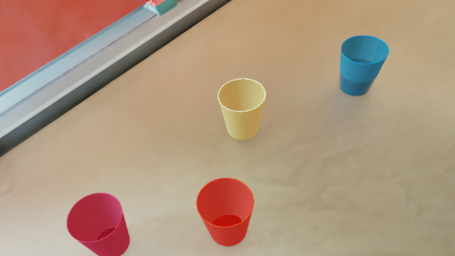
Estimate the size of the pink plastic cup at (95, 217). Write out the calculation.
Real size: about 10.1 cm
Endpoints: (75, 203), (129, 243)
Size in pixels = sqrt((129 - 75)^2 + (243 - 203)^2) = 67 px
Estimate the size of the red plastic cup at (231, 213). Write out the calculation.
Real size: about 9.6 cm
Endpoints: (213, 180), (244, 237)
Size in pixels = sqrt((244 - 213)^2 + (237 - 180)^2) = 65 px
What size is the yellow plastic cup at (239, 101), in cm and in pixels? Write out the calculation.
Real size: about 10.4 cm
Endpoints: (232, 137), (245, 78)
Size in pixels = sqrt((245 - 232)^2 + (137 - 78)^2) = 60 px
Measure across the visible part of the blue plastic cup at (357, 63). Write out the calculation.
Real size: about 7.6 cm
Endpoints: (340, 55), (378, 74)
Size in pixels = sqrt((378 - 340)^2 + (74 - 55)^2) = 42 px
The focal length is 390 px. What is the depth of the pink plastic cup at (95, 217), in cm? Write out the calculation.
Distance = focal length * real size / size in pixels = 390 * 10.1 / 67 = 58.8 cm
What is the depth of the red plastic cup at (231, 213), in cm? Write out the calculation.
Distance = focal length * real size / size in pixels = 390 * 9.6 / 65 = 57.6 cm
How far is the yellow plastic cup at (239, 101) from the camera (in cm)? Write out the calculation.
Distance = focal length * real size / size in pixels = 390 * 10.4 / 60 = 67.6 cm
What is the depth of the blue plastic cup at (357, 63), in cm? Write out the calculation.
Distance = focal length * real size / size in pixels = 390 * 7.6 / 42 = 70.6 cm
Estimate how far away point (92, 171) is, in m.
0.694
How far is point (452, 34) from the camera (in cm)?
79.3
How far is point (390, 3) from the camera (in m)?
0.876
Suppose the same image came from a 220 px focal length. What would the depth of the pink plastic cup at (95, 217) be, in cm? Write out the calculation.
Distance = focal length * real size / size in pixels = 220 * 10.1 / 67 = 33.2 cm
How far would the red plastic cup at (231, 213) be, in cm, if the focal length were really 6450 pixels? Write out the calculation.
Distance = focal length * real size / size in pixels = 6450 * 9.6 / 65 = 952.6 cm
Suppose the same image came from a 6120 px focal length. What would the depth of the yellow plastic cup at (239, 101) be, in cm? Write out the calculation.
Distance = focal length * real size / size in pixels = 6120 * 10.4 / 60 = 1060.8 cm
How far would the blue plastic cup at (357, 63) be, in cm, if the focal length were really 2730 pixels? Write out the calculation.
Distance = focal length * real size / size in pixels = 2730 * 7.6 / 42 = 494.0 cm
